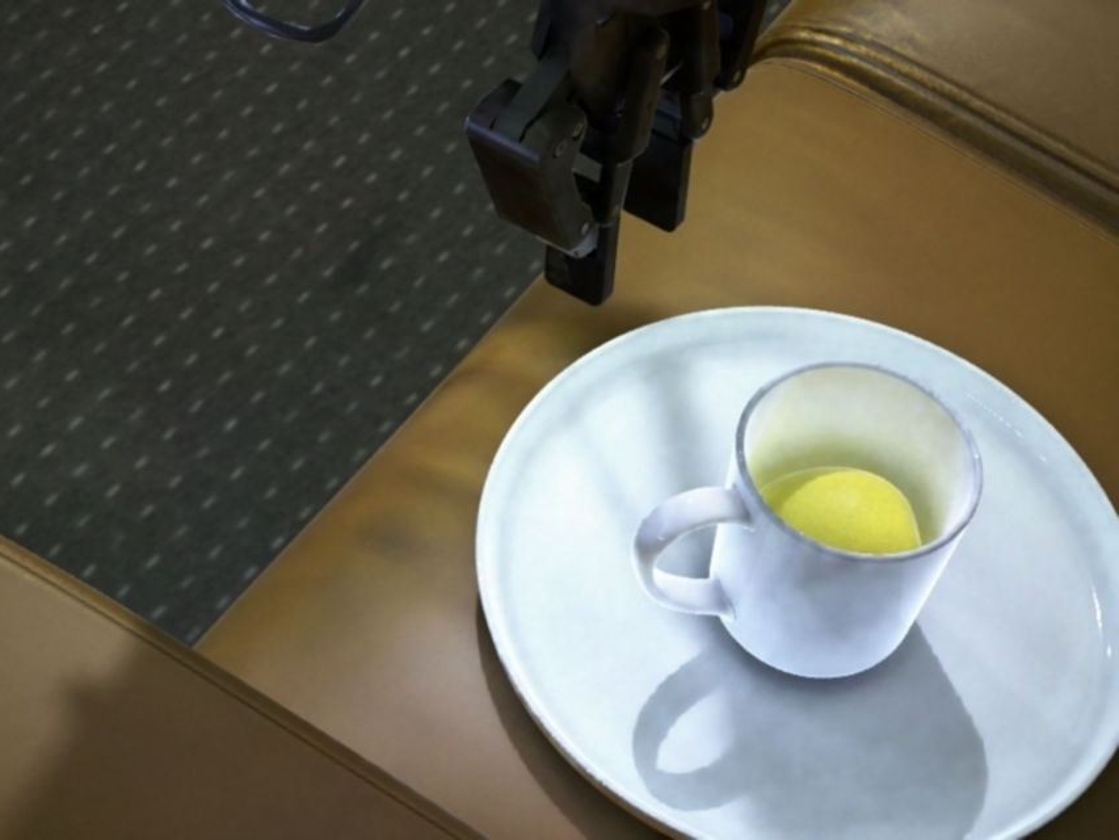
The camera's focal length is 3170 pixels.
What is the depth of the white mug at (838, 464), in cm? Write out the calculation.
Actual size ≈ 12.0 cm
Edge pixels: (737, 641), (893, 368)
Apparent size = √((893 - 737)² + (641 - 368)²) = 314 px
Distance from the camera = focal length · actual size / apparent size = 3170 · 12.0 / 314 = 121.1 cm
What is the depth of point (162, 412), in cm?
191.3
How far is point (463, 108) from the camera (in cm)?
209.1
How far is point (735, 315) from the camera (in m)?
1.308
